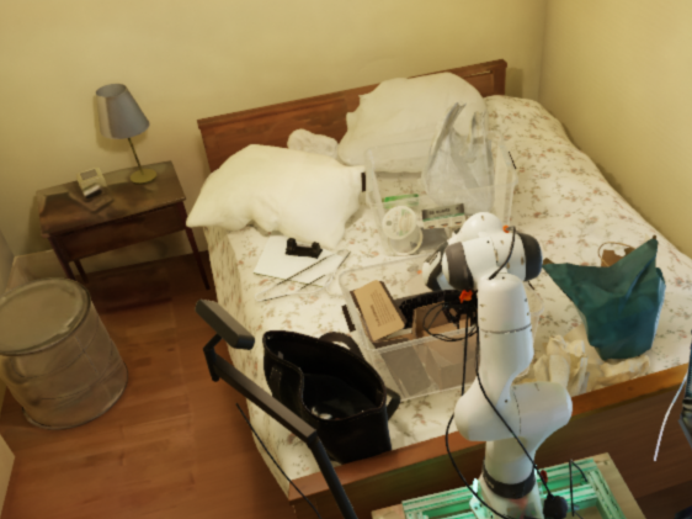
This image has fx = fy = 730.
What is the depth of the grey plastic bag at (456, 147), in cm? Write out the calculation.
Physical size ≈ 23.2 cm
Edge pixels: (428, 149), (491, 145)
Size in pixels = √((491 - 428)² + (149 - 145)²) = 63 px
Distance = focal length · physical size / size in pixels = 730 · 23.2 / 63 = 268.8 cm
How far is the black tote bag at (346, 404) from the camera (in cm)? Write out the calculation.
Physical size ≈ 44.8 cm
Edge pixels: (278, 330), (389, 451)
Size in pixels = √((389 - 278)² + (451 - 330)²) = 164 px
Distance = focal length · physical size / size in pixels = 730 · 44.8 / 164 = 199.4 cm
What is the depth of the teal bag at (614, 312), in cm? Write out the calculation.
Physical size ≈ 34.7 cm
Edge pixels: (598, 248), (627, 358)
Size in pixels = √((627 - 598)² + (358 - 248)²) = 114 px
Distance = focal length · physical size / size in pixels = 730 · 34.7 / 114 = 222.2 cm
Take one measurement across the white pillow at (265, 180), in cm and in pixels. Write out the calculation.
Physical size ≈ 60.1 cm
Edge pixels: (214, 173), (358, 195)
Size in pixels = √((358 - 214)² + (195 - 173)²) = 146 px
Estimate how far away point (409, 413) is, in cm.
210.5
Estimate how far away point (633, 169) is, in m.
3.187
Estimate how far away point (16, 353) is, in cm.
280.4
